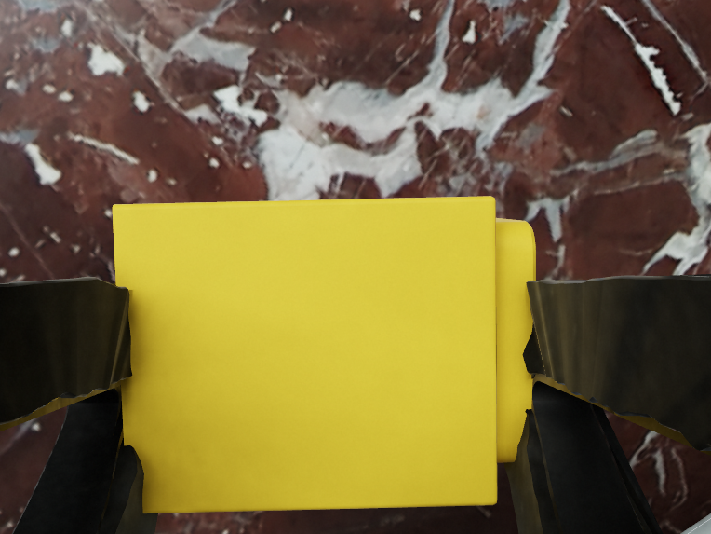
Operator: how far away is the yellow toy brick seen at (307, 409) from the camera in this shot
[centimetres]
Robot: 7.6
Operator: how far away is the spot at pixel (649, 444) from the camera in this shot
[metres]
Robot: 0.196
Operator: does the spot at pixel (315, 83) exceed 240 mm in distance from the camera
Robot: nope
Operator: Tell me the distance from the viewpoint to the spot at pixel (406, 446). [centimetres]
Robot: 7.6
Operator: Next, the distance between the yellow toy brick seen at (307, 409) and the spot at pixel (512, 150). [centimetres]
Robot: 12.2
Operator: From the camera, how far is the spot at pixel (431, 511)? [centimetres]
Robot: 19.4
